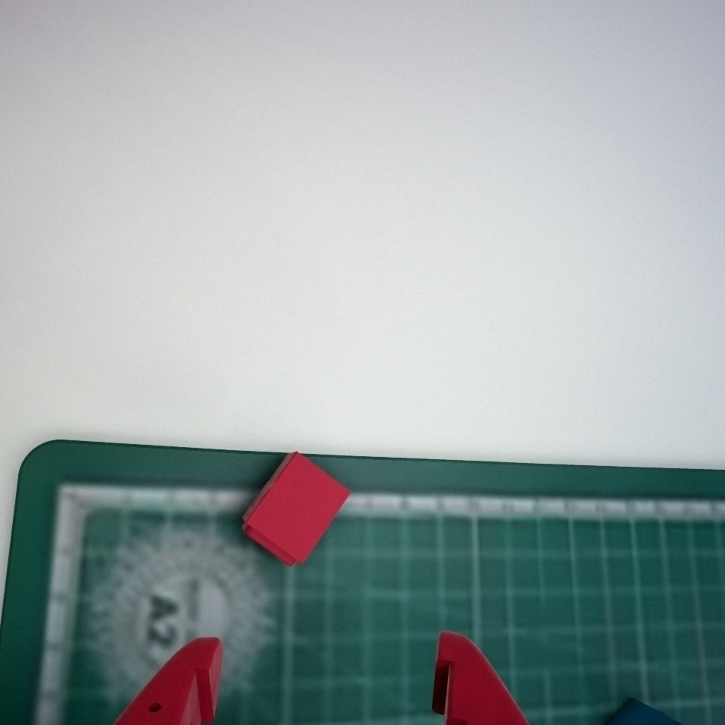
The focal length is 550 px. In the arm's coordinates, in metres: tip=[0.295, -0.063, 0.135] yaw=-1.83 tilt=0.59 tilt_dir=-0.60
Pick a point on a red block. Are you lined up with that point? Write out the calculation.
Red block: at (300, 522)
Spot straight below the gripper: (281, 586)
Offset right in the image ~ 0.001 m
Offset up in the image ~ 0.018 m
Image right, in the arm's axes = (cos(yaw), sin(yaw)) = (cos(-1.83), sin(-1.83)) = (-0.256, -0.967)
Image up, in the arm's axes = (-sin(yaw), cos(yaw)) = (0.967, -0.256)
Move = offset right * image right + offset up * image up = 0.001 * (-0.256, -0.967) + 0.018 * (0.967, -0.256) = (0.017, -0.006) m
New position = tip + move = (0.295, -0.063) + (0.017, -0.006) = (0.312, -0.069) m
Distance to move = sqrt(0.017**2 + (-0.006)**2) = 0.018 m
Lined up (within 0.02 m)? 0.018 < 0.02, so yes
